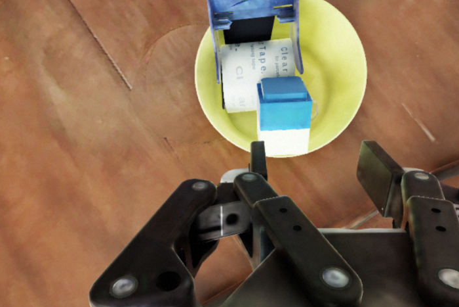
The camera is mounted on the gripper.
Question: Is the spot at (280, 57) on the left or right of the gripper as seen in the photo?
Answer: left

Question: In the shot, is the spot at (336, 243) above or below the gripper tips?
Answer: below

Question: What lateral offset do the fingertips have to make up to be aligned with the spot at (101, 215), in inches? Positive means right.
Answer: -6.0

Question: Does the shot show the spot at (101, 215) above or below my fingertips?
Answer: below

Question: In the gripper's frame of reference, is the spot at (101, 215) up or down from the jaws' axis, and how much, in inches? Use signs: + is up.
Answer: -3.4

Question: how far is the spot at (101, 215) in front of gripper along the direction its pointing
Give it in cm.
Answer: 6.6

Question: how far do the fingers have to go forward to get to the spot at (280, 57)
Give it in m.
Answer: 0.072

